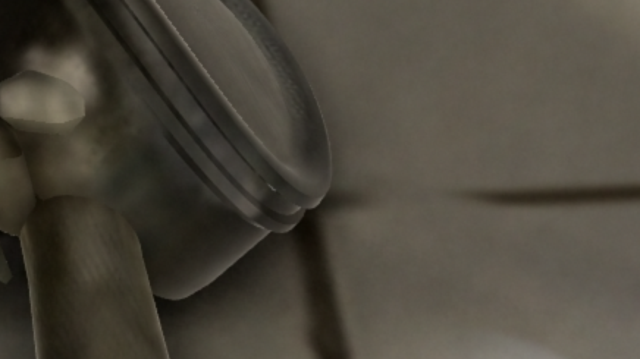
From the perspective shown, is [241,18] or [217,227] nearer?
[217,227]

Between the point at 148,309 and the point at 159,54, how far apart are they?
0.115 ft

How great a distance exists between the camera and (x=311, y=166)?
1.177ft

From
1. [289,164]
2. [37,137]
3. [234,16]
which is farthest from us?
[234,16]

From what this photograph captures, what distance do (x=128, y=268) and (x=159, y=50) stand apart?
1.20 inches

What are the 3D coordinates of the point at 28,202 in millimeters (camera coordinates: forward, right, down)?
(326, -40, 3)

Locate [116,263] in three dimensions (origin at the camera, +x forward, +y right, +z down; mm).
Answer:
(324, -28, 11)

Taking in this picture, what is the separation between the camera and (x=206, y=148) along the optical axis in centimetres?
32.6

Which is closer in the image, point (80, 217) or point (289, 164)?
point (80, 217)

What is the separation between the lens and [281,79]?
378mm

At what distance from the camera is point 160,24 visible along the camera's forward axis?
31.8 cm

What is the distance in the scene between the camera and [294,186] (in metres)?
0.34

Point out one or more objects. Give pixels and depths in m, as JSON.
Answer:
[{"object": "grey metal fitting", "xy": [172, 137], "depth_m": 0.323}]

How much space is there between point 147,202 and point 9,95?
2.5cm

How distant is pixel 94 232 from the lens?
0.32 meters

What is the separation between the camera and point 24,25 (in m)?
0.32

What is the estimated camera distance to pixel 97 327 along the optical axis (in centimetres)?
31.7
